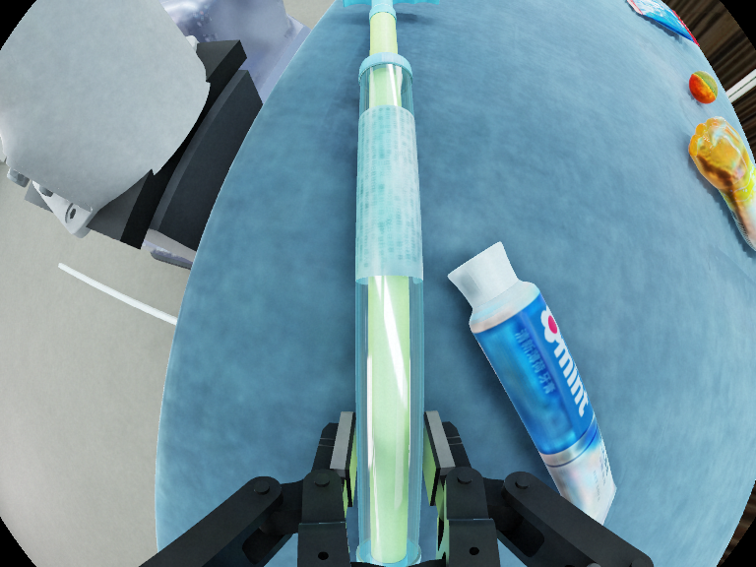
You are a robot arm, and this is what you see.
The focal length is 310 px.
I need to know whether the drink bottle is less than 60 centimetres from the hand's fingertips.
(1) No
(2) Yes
(2) Yes
